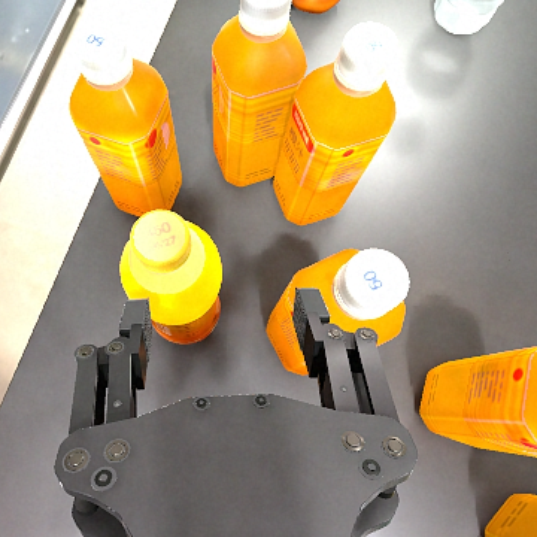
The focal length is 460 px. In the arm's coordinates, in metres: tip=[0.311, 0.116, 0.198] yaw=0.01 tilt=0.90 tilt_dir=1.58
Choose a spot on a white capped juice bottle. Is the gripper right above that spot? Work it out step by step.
White capped juice bottle: at (252, 63)
Spot straight below the gripper: (219, 362)
Error right in the picture ≈ 0.033 m
Error up in the picture ≈ 0.184 m
Picture right, in the arm's axes = (cos(yaw), sin(yaw)) = (cos(0.01), sin(0.01)) = (1.000, 0.010)
Picture up, in the arm's axes = (-sin(yaw), cos(yaw)) = (-0.010, 1.000)
Move = error right * picture right + error up * picture up = 0.033 * (1.000, 0.010) + 0.184 * (-0.010, 1.000) = (0.031, 0.184) m
Target = tip + move = (0.311, 0.116) + (0.031, 0.184) = (0.342, 0.300) m
Distance to move = sqrt(0.031^2 + 0.184^2) = 0.187 m
Lined up (within 0.02 m)? 0.187 >= 0.02, so no
